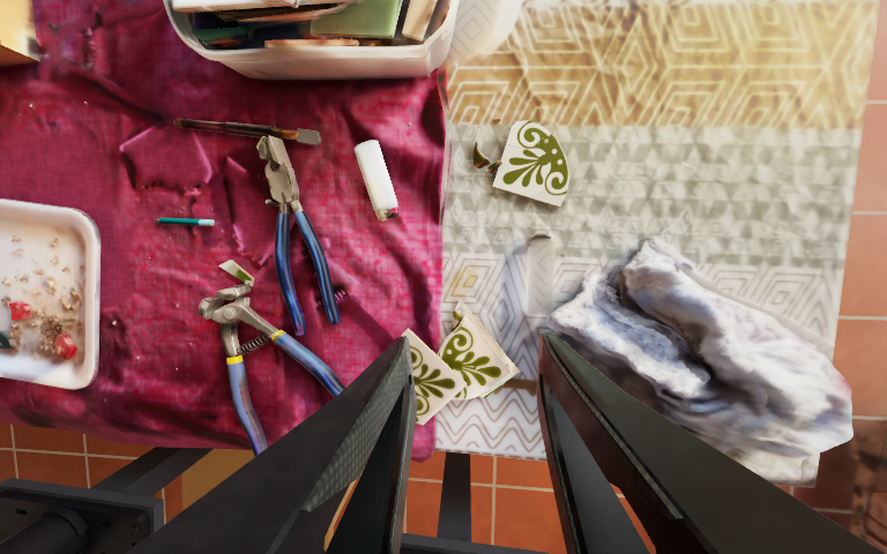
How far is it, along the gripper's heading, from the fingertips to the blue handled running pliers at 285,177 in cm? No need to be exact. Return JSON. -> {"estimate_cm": 23}
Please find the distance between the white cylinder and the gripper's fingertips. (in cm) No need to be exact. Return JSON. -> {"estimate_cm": 24}
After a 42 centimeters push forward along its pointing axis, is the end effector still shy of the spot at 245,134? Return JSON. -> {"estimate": false}
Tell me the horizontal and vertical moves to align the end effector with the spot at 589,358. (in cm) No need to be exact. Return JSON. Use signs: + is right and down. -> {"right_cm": 13, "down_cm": 15}
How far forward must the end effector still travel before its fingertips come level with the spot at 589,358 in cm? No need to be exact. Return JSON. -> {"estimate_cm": 14}
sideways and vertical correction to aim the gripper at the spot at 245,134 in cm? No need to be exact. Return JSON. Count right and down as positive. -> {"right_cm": -22, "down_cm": -3}
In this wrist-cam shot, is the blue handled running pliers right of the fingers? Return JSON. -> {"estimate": false}
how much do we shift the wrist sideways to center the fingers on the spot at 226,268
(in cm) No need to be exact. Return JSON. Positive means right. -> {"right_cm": -25}
